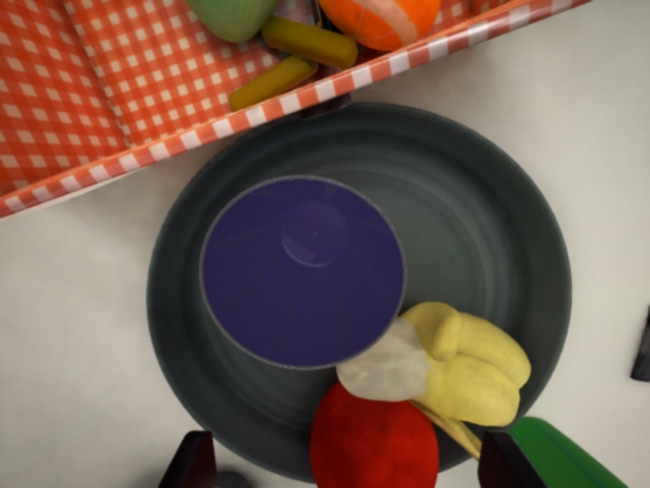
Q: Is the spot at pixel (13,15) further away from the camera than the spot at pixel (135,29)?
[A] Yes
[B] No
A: [B]
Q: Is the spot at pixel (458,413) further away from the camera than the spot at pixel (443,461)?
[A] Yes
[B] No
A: [B]
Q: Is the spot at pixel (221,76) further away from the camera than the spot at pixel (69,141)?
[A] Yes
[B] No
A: [A]
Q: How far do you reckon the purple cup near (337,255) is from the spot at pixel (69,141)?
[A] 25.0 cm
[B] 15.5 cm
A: [B]
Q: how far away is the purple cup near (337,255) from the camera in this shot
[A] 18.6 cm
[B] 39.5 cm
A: [A]
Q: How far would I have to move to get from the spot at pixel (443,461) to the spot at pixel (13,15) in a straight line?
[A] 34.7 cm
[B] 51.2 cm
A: [A]
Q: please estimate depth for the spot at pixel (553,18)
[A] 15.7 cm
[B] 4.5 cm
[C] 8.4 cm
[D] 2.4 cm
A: [A]
